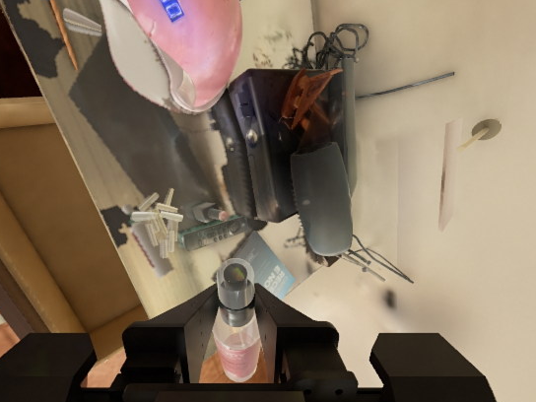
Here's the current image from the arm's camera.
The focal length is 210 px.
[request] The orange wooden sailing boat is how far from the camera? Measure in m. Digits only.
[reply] 0.381
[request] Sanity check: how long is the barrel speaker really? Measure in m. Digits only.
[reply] 0.219
